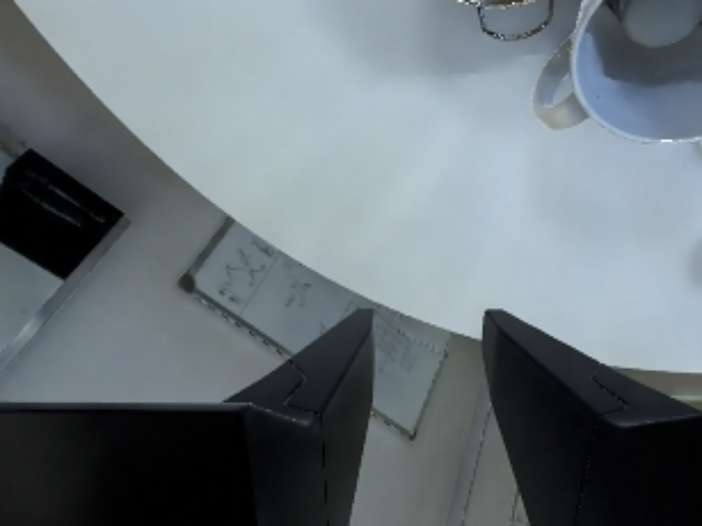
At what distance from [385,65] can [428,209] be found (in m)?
0.143

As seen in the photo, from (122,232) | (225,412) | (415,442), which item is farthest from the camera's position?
(415,442)

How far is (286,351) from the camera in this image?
1.339m

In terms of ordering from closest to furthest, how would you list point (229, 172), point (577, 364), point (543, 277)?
point (577, 364), point (543, 277), point (229, 172)

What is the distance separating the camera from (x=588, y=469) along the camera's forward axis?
0.194 feet

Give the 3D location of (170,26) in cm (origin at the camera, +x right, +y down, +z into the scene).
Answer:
(-13.9, -18.5, 39.0)

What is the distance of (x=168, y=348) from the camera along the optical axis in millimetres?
1174

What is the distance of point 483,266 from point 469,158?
0.138 metres

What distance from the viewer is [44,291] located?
1050mm

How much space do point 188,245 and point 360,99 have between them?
98.9 cm

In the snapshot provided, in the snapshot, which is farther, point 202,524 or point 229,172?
point 229,172

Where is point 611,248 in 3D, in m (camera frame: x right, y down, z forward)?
(0.223, -0.012, 0.381)

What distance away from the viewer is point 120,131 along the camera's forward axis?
1.228m

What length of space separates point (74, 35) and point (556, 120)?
16.83 inches

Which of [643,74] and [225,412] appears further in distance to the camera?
[643,74]

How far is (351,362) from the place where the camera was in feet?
0.254

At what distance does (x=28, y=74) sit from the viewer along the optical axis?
114.0 cm

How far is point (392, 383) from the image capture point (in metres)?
1.529

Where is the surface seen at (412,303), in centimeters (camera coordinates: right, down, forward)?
(8.0, 5.1, 58.2)

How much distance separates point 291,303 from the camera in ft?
4.510

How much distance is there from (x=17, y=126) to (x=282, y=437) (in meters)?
1.307

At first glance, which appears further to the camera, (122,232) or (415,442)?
(415,442)

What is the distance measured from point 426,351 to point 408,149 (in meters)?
1.329
